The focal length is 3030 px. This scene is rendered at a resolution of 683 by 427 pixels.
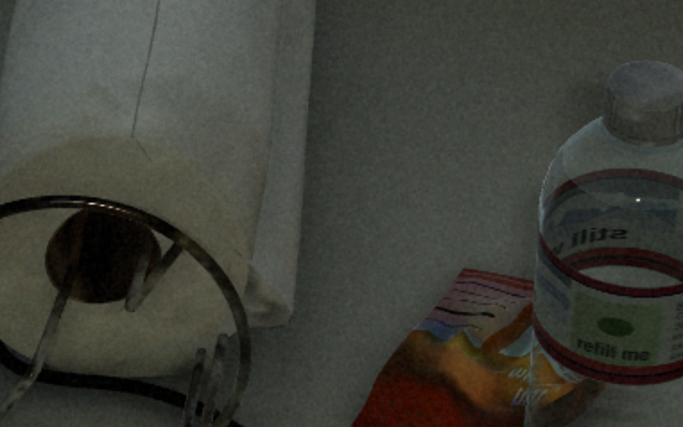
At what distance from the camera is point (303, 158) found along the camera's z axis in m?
1.205

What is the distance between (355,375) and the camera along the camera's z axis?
115.4 centimetres

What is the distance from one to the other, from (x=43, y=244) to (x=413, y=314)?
15.8 cm

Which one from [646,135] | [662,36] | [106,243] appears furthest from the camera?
[662,36]

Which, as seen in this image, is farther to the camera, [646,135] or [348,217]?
[348,217]

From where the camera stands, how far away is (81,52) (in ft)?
3.730

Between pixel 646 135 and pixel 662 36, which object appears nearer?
pixel 646 135

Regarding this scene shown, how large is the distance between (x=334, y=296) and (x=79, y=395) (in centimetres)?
11.4

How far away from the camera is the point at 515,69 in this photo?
131.6 centimetres

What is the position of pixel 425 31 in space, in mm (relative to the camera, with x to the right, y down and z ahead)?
(37, -80, 1338)

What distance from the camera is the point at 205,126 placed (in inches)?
44.00

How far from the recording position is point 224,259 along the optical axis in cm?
111.6

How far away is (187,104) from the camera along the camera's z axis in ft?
3.667

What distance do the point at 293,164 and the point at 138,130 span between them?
111mm

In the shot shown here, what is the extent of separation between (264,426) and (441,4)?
292 millimetres

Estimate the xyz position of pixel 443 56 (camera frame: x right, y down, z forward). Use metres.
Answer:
(0.045, -0.068, 1.323)

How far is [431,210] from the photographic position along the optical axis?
4.055 feet
